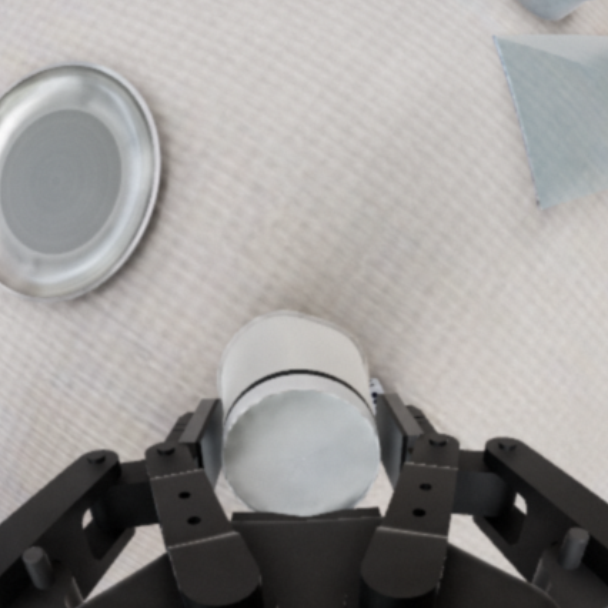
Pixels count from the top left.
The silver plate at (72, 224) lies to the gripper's left.
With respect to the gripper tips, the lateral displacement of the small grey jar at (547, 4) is 15 cm right.
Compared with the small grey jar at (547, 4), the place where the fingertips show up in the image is lower.
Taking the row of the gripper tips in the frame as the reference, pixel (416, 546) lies below it.
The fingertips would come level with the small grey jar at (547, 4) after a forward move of 7 cm.
